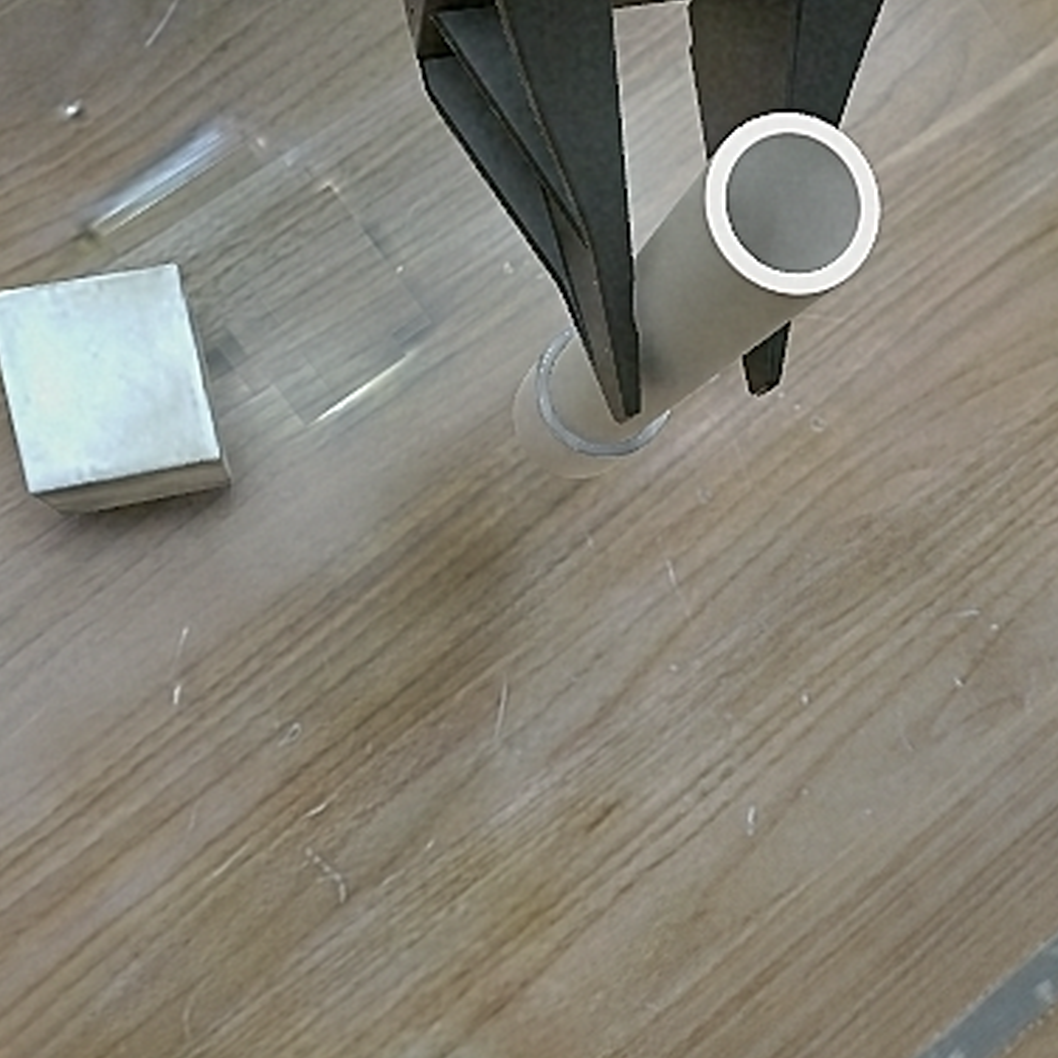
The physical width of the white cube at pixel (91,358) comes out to 5.2 cm.
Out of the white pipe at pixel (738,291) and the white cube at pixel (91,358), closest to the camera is the white pipe.
